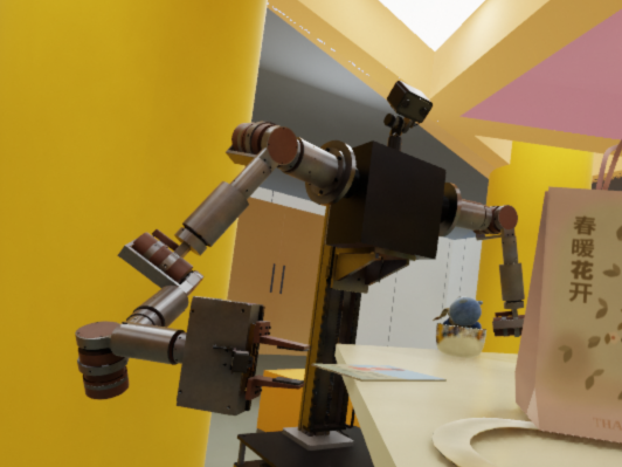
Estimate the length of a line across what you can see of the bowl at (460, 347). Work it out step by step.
True span ≈ 10.2 cm
Edges: (436, 338), (483, 344)
Span in pixels = √((483 − 436)² + (344 − 338)²) = 47 px
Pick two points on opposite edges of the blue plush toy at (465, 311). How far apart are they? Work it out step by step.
True span ≈ 8.4 cm
Edges: (443, 309), (481, 314)
Span in pixels = √((481 − 443)² + (314 − 309)²) = 38 px
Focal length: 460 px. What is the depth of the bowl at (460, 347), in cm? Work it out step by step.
Depth = focal length × true span / span in pixels = 460 × 10.2 / 47 = 99.8 cm
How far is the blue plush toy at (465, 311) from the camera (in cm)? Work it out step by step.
Depth = focal length × true span / span in pixels = 460 × 8.4 / 38 = 101.7 cm
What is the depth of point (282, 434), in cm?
151.6
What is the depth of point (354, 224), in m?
1.24
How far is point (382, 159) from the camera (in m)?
1.25
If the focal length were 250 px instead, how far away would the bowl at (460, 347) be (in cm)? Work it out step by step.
Depth = focal length × true span / span in pixels = 250 × 10.2 / 47 = 54.3 cm
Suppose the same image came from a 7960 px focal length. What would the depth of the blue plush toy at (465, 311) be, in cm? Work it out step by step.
Depth = focal length × true span / span in pixels = 7960 × 8.4 / 38 = 1759.6 cm
